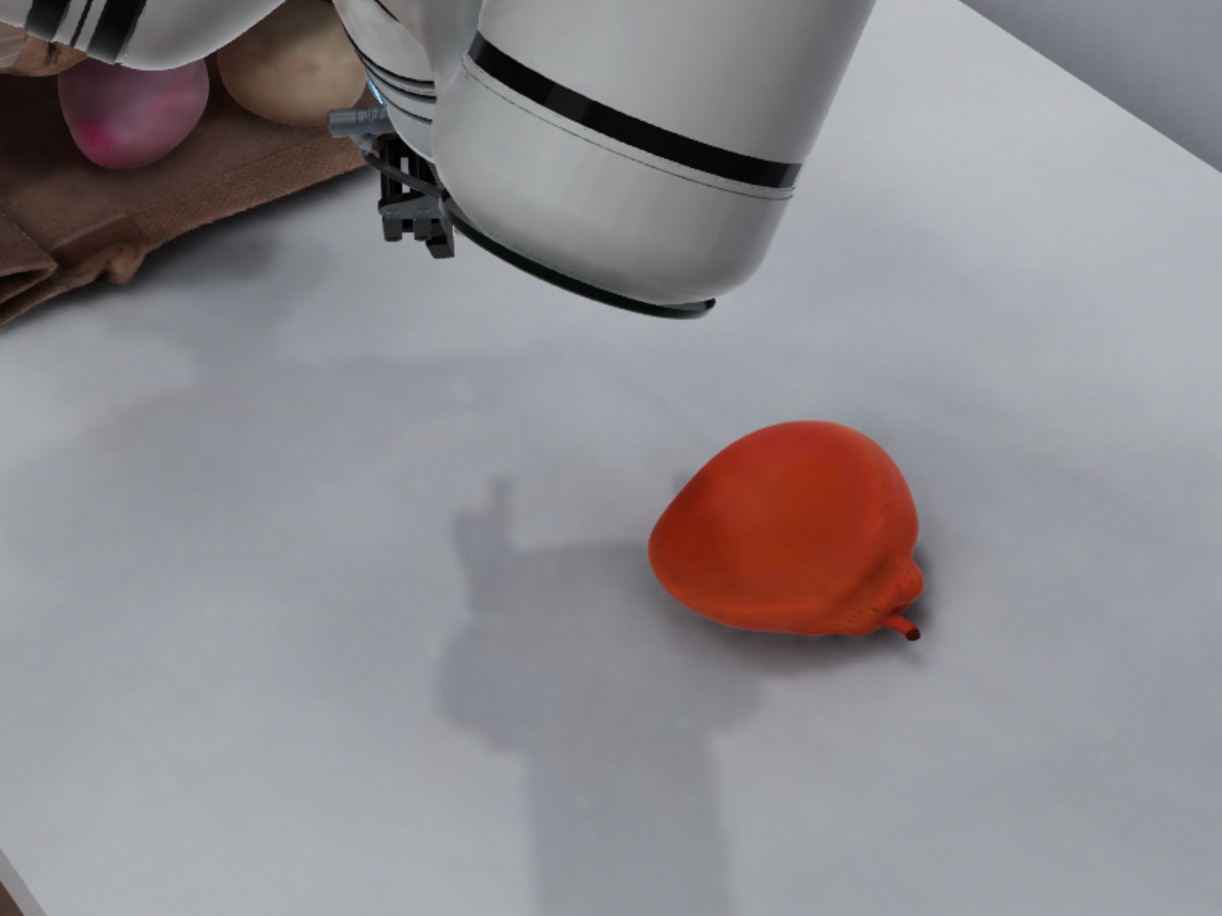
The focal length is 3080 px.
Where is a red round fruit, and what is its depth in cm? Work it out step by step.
Pixel: (797, 543)
Edge pixels: (657, 521), (918, 532)
Apparent span = √((918 - 657)² + (532 - 521)²) = 261 px
Real span ≈ 9.1 cm
Distance = focal length · real span / apparent span = 3080 · 9.1 / 261 = 107.4 cm
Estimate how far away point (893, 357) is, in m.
1.189
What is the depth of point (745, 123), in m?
0.555
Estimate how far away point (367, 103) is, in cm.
134.1
